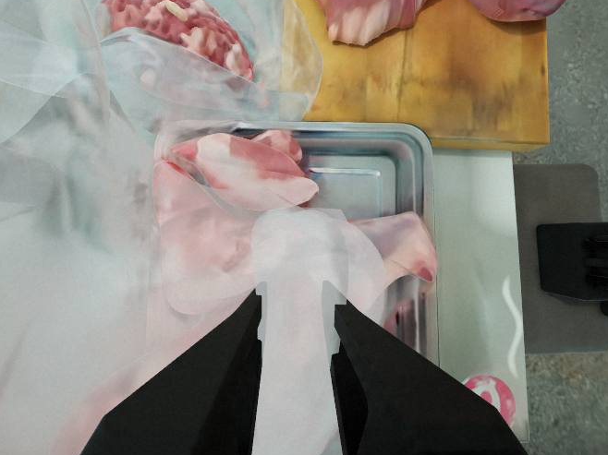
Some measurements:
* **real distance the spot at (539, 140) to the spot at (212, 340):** 39.8 centimeters
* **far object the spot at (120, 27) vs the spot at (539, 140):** The spot at (539, 140)
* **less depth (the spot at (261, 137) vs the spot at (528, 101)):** The spot at (261, 137)
